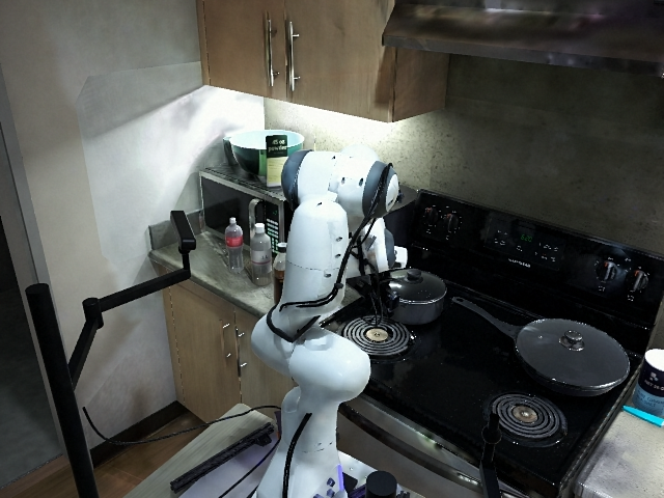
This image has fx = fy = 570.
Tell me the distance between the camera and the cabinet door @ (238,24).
From the lens, the cabinet door @ (238,24) is about 191cm away.

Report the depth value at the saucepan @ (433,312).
The estimated depth of the saucepan @ (433,312) from the camera is 162cm.

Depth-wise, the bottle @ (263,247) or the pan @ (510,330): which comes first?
Of the bottle @ (263,247) and the pan @ (510,330), the one in front from the camera's view is the pan.

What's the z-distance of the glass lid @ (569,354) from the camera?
Relative to the camera, the glass lid @ (569,354) sits at a depth of 139cm.

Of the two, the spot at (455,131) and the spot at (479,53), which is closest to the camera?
Out of the spot at (455,131) and the spot at (479,53), closest to the camera is the spot at (479,53).

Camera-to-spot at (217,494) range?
Looking through the camera, the spot at (217,494) is about 122cm away.

